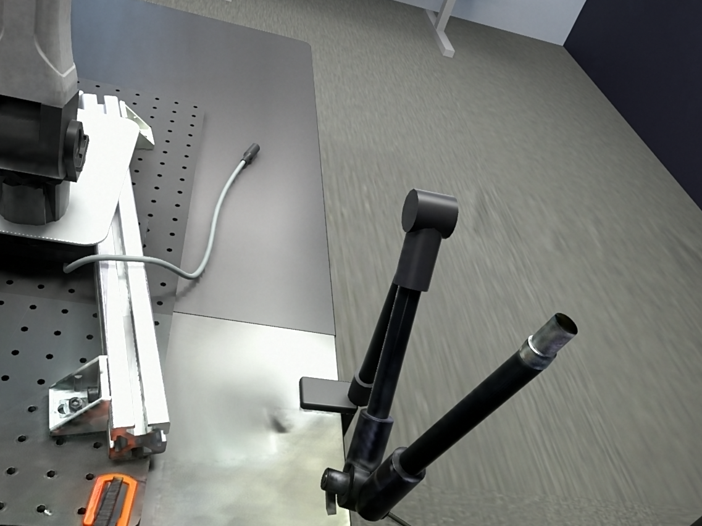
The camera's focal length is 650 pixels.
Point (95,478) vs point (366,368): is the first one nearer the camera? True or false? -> true
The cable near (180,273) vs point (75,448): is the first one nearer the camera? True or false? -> false
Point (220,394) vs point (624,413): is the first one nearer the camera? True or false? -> true
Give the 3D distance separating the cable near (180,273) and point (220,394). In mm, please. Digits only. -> 119
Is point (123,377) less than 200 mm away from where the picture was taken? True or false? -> false
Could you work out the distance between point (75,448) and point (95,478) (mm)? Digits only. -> 29
